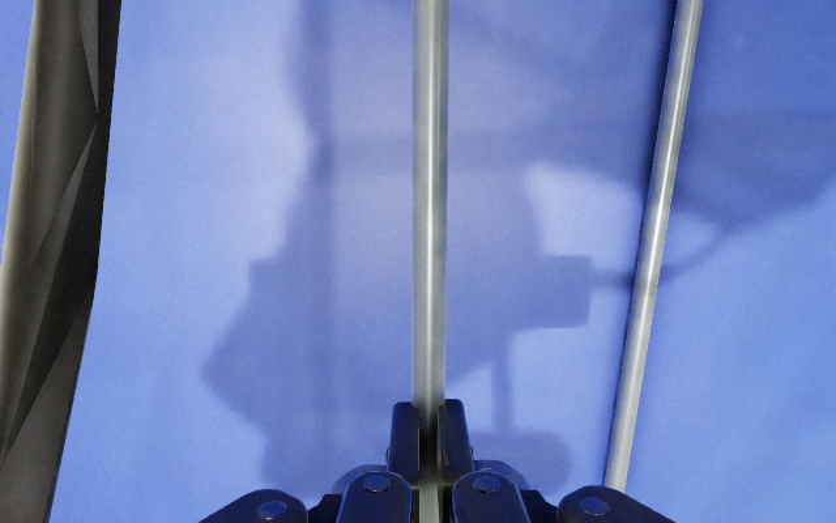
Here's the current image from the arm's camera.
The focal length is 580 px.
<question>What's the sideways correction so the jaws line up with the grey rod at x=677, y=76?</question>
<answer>right: 91 millimeters</answer>
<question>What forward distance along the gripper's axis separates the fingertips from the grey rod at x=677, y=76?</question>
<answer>80 millimeters</answer>
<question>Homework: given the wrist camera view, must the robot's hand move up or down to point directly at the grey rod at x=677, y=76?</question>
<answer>up</answer>
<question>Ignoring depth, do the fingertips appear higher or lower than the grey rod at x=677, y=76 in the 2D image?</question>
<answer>lower</answer>
